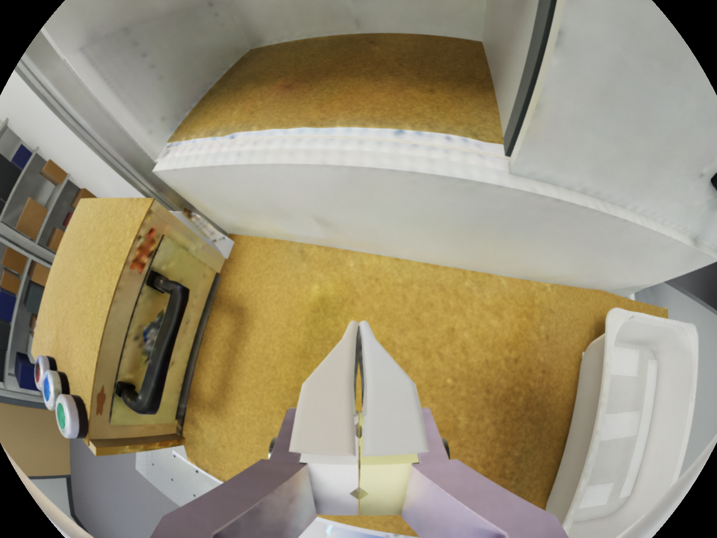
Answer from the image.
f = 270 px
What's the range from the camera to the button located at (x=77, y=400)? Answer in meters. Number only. 0.215
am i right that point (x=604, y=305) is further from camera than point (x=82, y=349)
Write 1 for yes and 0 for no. 1
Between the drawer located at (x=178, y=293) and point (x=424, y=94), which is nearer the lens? point (x=424, y=94)
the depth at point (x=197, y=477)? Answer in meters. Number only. 0.533
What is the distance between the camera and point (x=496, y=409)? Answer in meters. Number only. 0.352
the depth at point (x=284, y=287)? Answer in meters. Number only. 0.485
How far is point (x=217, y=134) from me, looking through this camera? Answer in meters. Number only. 0.313
